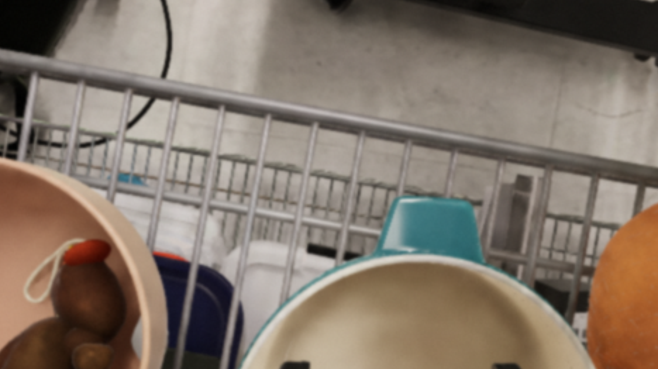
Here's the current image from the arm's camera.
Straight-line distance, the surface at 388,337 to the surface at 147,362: 0.096 m.
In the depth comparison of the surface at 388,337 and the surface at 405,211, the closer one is the surface at 405,211.
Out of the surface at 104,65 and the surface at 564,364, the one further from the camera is the surface at 104,65.
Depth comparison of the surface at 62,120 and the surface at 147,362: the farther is the surface at 62,120.
